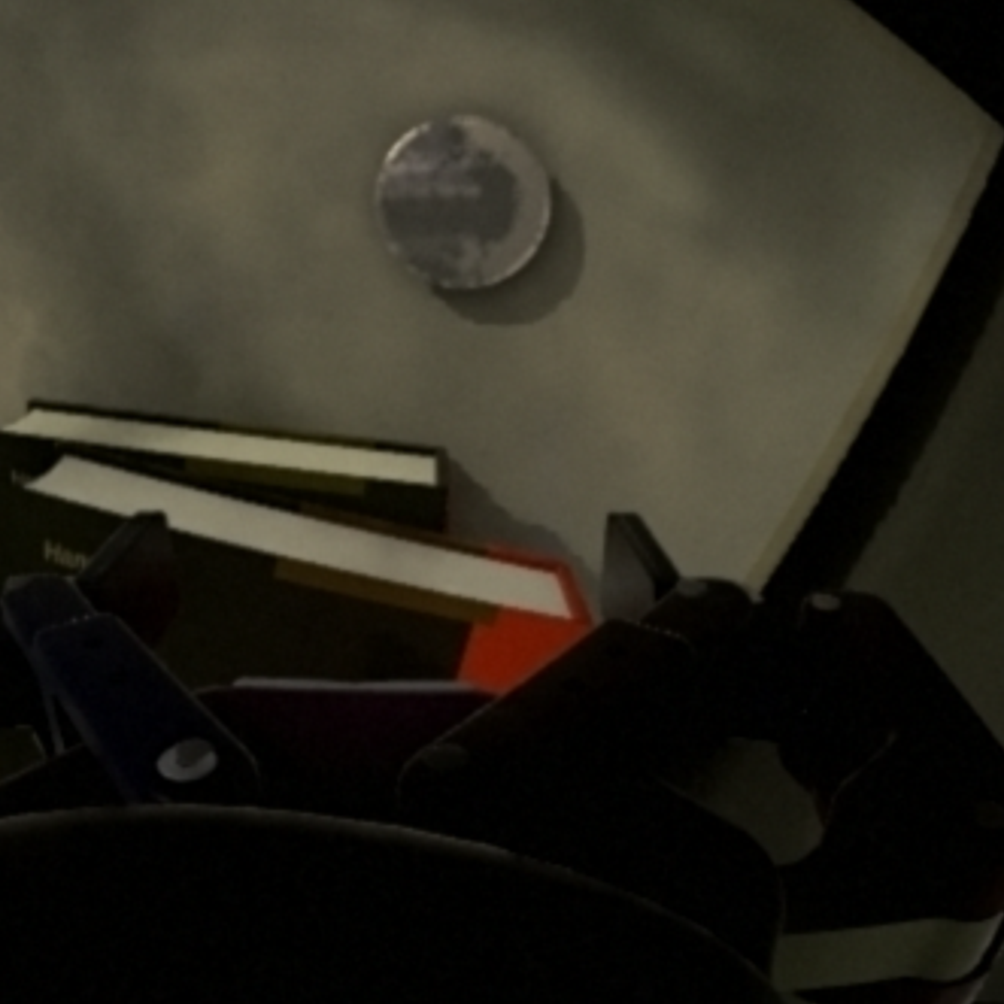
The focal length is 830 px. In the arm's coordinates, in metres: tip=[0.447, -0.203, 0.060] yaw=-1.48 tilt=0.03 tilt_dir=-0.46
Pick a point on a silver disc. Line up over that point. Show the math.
Silver disc: pixel (447, 232)
Where the gripper would land: (403, 393)
Offset right in the image ~ 0.016 m
Offset up in the image ~ 0.063 m
Image right, in the arm's axes = (cos(yaw), sin(yaw)) = (cos(-1.48), sin(-1.48)) = (0.091, -0.996)
Image up, in the arm's axes = (-sin(yaw), cos(yaw)) = (0.996, 0.091)
Move = offset right * image right + offset up * image up = 0.016 * (0.091, -0.996) + 0.063 * (0.996, 0.091) = (0.064, -0.010) m
Goal = tip + move = (0.447, -0.203) + (0.064, -0.010) = (0.511, -0.213) m
Distance to move = sqrt(0.064**2 + (-0.010)**2) = 0.065 m
Already lined up (within 0.02 m)? 0.065 >= 0.02, so no
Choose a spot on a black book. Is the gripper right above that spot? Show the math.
Black book: pixel (386, 489)
Where the gripper would land: (403, 393)
Offset right in the image ~ -0.003 m
Offset up in the image ~ -0.012 m
Image right, in the arm's axes = (cos(yaw), sin(yaw)) = (cos(-1.48), sin(-1.48)) = (0.091, -0.996)
Image up, in the arm's axes = (-sin(yaw), cos(yaw)) = (0.996, 0.091)
Move = offset right * image right + offset up * image up = -0.003 * (0.091, -0.996) + (-0.012) * (0.996, 0.091) = (-0.012, 0.002) m
Goal = tip + move = (0.447, -0.203) + (-0.012, 0.002) = (0.435, -0.201) m
Distance to move = sqrt((-0.012)**2 + 0.002**2) = 0.012 m
Lined up (within 0.02 m)? 0.012 < 0.02, so yes
